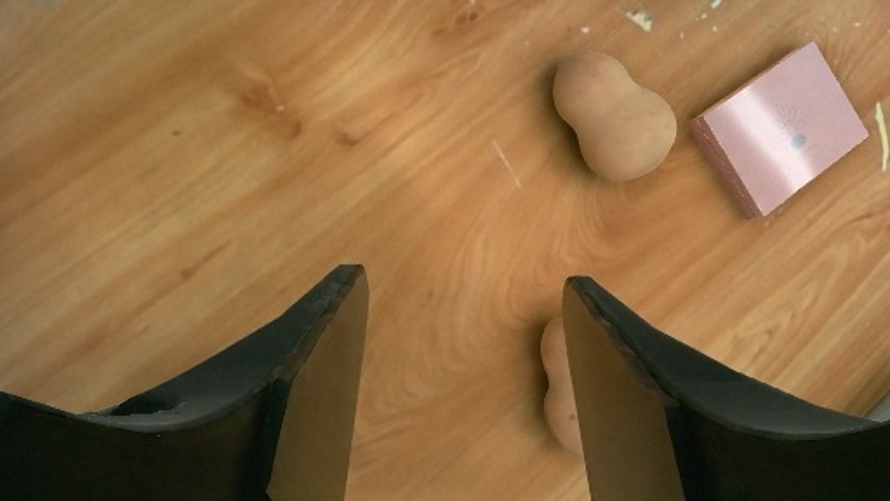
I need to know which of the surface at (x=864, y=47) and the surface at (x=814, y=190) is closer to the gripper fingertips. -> the surface at (x=814, y=190)
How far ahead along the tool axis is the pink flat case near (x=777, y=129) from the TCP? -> 13.8 centimetres
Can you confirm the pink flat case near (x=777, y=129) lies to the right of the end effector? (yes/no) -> yes
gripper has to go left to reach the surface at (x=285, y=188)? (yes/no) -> yes
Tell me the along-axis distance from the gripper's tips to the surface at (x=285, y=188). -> 8.5 centimetres
